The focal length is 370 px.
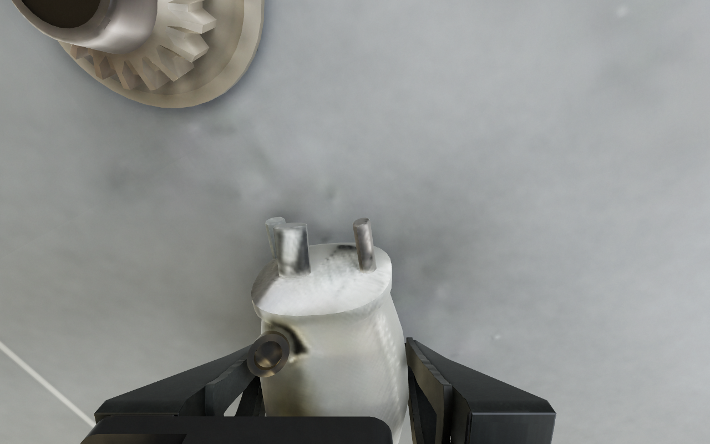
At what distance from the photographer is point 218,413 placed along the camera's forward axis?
10.6 centimetres

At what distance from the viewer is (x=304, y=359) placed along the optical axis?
124 mm

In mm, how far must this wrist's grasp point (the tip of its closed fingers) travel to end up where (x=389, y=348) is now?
43

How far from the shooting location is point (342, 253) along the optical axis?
0.449 feet

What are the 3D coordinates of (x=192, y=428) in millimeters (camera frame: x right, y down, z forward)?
(-37, 47, 84)

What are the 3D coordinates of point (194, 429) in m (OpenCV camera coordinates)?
(-0.036, 0.047, 0.084)

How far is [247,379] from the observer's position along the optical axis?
0.13 m

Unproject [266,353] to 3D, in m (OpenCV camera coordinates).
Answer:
(-0.029, 0.043, 0.122)

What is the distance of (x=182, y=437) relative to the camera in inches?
3.26

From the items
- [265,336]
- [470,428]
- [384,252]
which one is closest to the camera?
[470,428]

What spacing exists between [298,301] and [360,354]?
0.091ft

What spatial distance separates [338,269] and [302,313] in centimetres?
2.1

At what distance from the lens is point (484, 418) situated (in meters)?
0.09

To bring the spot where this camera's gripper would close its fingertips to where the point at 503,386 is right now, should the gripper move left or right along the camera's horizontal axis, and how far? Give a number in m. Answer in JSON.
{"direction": "right", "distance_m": 0.048}

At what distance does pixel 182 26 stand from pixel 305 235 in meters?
0.07

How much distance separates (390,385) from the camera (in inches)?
5.27

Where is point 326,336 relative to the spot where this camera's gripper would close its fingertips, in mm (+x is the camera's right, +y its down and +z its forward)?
(-2, -21, -48)

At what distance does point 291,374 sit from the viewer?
0.417ft

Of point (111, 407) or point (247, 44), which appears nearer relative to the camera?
point (111, 407)

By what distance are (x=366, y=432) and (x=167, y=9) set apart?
5.00 inches

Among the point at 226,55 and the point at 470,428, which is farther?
the point at 226,55

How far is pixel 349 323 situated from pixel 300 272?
0.02m

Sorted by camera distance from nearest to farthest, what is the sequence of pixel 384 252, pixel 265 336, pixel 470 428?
1. pixel 470 428
2. pixel 265 336
3. pixel 384 252

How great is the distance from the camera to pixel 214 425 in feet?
0.28

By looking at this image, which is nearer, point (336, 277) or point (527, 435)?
point (527, 435)

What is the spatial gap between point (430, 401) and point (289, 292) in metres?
0.06
